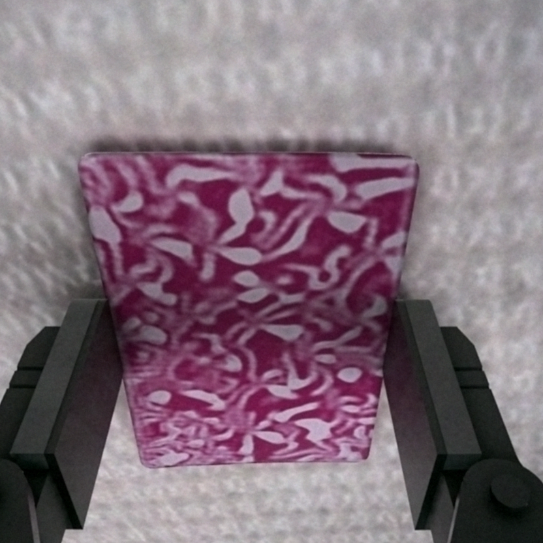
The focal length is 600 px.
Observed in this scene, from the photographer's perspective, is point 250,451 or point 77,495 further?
point 250,451

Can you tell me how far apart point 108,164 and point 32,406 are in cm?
4.1

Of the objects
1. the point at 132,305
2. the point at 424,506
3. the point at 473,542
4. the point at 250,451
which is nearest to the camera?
the point at 473,542

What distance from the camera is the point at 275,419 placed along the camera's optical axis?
14.2 centimetres

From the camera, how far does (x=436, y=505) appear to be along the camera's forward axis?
9.5 cm

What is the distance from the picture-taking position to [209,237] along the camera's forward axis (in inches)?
4.31

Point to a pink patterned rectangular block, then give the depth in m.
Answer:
[206, 301], 0.119 m

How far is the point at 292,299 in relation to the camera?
4.68 inches

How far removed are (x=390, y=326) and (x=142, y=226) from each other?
5.2cm

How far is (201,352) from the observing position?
0.128 m

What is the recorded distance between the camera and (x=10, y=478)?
85mm

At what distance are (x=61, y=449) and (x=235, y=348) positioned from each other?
44mm

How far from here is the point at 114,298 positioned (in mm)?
118

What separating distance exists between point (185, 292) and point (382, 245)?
0.127ft

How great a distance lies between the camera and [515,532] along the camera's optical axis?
7.9 cm

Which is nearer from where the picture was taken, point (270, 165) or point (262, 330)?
point (270, 165)

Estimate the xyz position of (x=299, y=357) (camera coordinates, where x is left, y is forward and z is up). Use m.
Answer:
(-0.006, 0.129, -0.019)

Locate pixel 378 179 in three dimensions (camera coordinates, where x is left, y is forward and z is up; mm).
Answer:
(-18, 101, 15)
